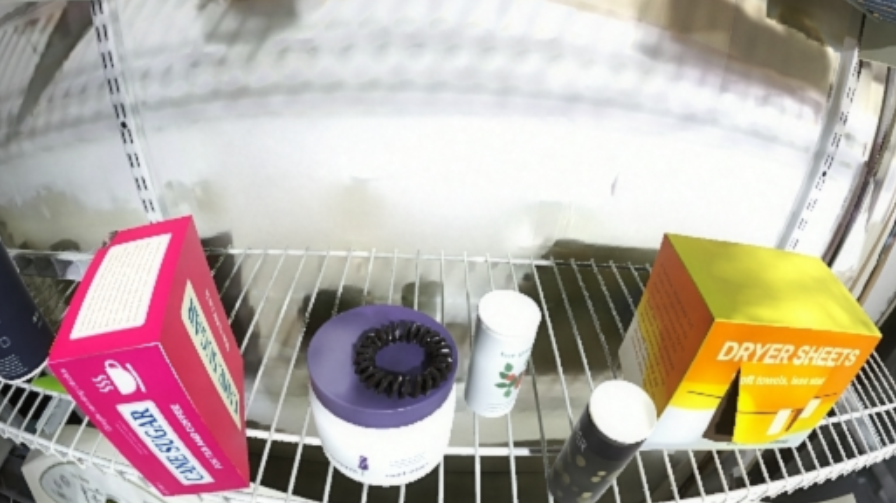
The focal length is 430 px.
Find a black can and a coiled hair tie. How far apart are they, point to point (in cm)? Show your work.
Black can: at (578, 468), depth ≈ 21.9 cm
Coiled hair tie: at (425, 379), depth ≈ 22.5 cm
Gap in the image plane ≈ 10.6 cm
Depth gap = 22.5 − 21.9 = 0.6 cm
Straight-line distance = √(gap in the image plane² + depth gap²) = √(10.6² + 0.6²) = 10.6 cm
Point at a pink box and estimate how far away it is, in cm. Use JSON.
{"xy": [151, 367], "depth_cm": 17.9}
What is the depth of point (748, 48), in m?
0.289
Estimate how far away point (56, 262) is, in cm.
45.4
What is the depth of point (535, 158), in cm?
41.8
